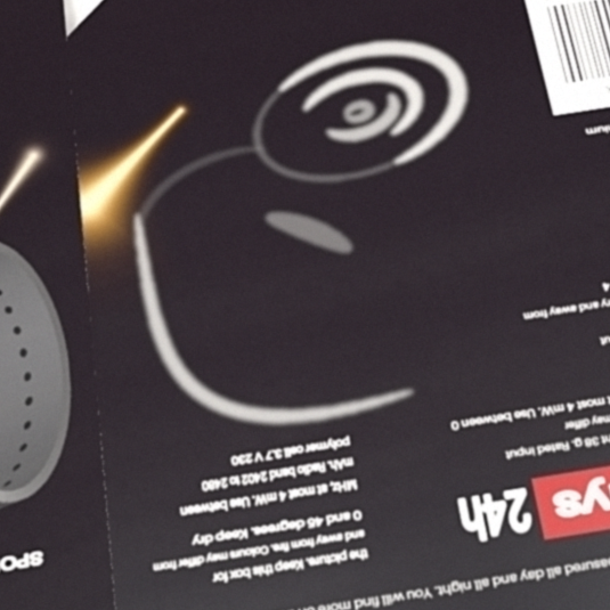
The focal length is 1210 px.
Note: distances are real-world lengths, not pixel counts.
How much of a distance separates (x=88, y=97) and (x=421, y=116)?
0.05 m

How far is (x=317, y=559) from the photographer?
5.78 inches

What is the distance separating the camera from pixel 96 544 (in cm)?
15.0

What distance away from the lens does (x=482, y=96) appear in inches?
6.67

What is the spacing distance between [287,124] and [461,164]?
25 mm

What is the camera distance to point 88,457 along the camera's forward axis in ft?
0.50

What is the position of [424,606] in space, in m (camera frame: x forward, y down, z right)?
(0.144, 0.036, 0.014)

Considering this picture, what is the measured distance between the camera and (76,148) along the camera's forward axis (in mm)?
170

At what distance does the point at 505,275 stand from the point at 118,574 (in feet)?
0.20

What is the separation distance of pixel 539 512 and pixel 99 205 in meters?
0.07

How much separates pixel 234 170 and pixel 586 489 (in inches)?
2.51

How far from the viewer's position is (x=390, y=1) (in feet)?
0.58

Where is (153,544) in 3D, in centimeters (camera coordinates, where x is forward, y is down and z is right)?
(14.9, 2.9, -1.9)

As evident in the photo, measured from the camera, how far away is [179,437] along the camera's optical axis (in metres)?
0.15

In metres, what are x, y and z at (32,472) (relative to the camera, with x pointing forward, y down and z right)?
(0.154, 0.021, -0.034)

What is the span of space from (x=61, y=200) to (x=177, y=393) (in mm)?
33

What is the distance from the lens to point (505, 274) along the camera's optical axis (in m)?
0.16

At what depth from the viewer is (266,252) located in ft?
0.53
